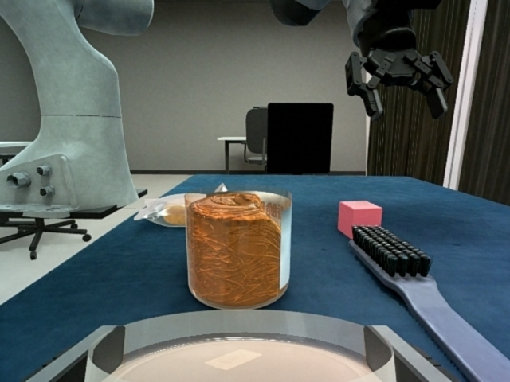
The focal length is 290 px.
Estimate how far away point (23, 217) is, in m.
0.406
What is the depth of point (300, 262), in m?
0.271
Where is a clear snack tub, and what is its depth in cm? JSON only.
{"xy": [231, 239], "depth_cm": 18.1}
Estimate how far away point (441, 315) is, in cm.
18.2
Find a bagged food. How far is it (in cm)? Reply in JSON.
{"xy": [170, 210], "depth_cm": 36.1}
